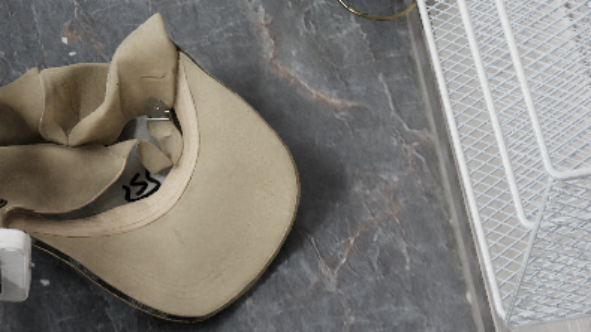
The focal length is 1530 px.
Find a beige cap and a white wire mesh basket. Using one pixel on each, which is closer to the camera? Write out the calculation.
Beige cap: pixel (210, 186), depth ≈ 107.2 cm
White wire mesh basket: pixel (545, 225), depth ≈ 67.3 cm
Compare the depths: 67.3 < 107.2
Closer: white wire mesh basket
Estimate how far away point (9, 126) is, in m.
1.056
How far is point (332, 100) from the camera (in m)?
1.176
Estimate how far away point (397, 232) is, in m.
1.110
